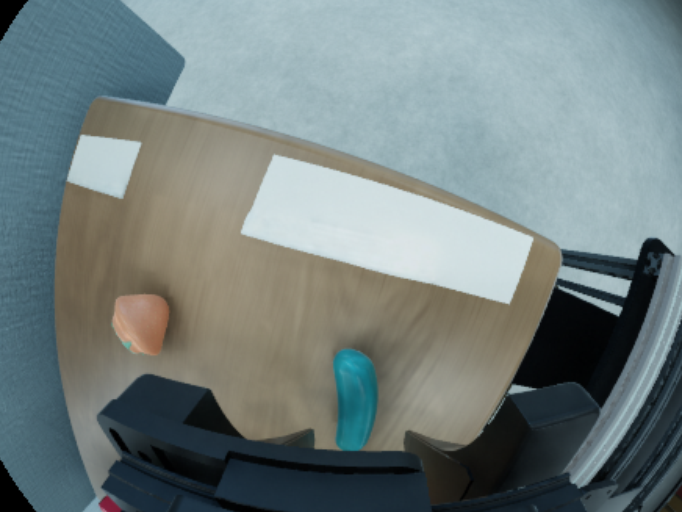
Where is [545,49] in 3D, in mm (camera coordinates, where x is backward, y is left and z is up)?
(-686, -757, 786)

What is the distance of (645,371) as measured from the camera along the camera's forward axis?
0.378ft

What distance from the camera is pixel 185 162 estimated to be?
0.518 ft

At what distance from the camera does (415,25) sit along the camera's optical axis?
72.7 centimetres

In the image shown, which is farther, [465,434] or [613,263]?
[613,263]

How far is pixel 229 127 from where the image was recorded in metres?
0.15

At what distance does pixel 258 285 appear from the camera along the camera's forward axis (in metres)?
0.16

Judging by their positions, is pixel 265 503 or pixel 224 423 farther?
pixel 224 423

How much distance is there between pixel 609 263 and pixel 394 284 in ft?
0.89

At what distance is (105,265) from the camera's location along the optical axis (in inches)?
6.72

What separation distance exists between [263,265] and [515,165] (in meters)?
0.88

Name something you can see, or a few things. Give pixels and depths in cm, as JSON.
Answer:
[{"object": "toy fruit", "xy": [150, 321], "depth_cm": 14.4}]

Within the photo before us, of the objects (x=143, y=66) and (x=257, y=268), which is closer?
(x=257, y=268)

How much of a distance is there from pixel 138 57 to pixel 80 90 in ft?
0.24

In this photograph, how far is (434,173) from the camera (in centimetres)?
77.8

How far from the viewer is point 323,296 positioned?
15.9 cm

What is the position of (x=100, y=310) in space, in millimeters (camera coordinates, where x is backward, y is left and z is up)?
(-176, 198, -45)

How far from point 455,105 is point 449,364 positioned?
2.765ft
